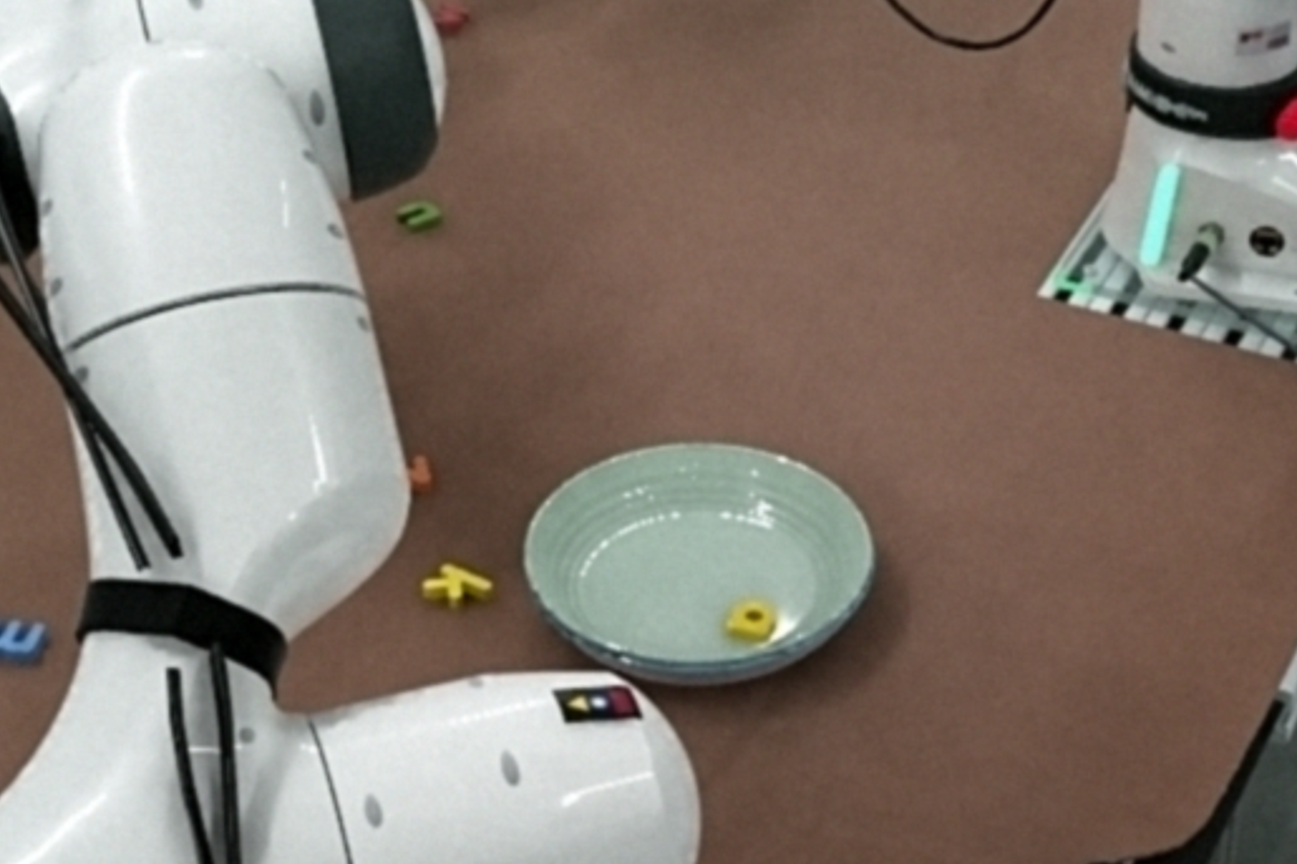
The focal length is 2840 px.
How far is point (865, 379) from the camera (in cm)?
182.2
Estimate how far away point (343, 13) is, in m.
1.08
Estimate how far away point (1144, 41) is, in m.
1.86
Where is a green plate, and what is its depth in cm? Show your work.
Position in the image: (789, 547)
Endpoints: (523, 555), (870, 555)
Apparent size = 870 − 523 = 347 px
Actual size ≈ 19.7 cm
Depth = focal length × actual size / apparent size = 2840 × 19.7 / 347 = 161.2 cm
